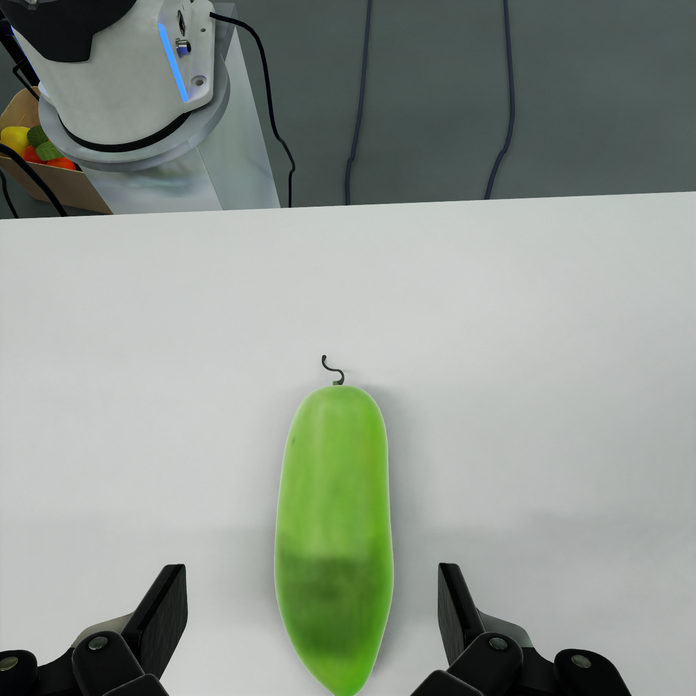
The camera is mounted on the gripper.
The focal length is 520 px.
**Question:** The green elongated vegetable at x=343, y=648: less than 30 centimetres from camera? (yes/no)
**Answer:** yes

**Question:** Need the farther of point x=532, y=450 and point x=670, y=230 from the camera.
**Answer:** point x=670, y=230

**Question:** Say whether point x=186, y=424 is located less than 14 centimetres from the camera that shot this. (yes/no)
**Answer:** no

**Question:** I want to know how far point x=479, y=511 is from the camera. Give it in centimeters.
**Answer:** 25.4 centimetres

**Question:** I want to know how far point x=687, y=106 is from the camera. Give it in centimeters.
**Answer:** 135.3 centimetres

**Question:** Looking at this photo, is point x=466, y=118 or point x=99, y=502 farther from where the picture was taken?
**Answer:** point x=466, y=118

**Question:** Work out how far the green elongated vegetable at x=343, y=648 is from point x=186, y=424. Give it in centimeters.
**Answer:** 13.7 centimetres

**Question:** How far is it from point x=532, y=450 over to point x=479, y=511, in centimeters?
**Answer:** 4.2 centimetres

